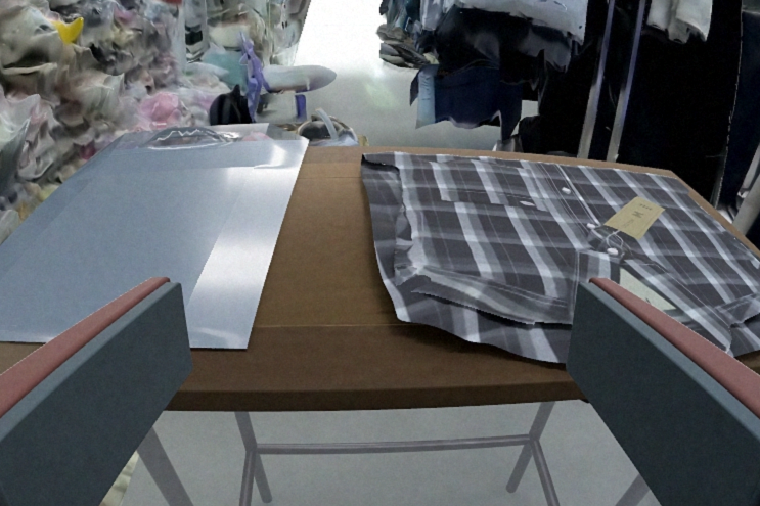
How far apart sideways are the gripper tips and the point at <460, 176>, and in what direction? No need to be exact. Right by 8 centimeters
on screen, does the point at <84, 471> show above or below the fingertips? Below
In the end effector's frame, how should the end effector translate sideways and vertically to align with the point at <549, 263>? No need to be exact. Right by 14 centimeters, down by 6 centimeters
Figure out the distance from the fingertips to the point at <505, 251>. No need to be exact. 31 centimeters
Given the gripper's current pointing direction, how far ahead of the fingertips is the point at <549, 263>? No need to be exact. 28 centimeters
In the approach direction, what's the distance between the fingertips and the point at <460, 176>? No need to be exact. 42 centimeters
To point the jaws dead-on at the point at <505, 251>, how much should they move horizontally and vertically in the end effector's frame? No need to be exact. Right by 10 centimeters, down by 5 centimeters
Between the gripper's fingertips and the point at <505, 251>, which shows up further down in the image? The gripper's fingertips
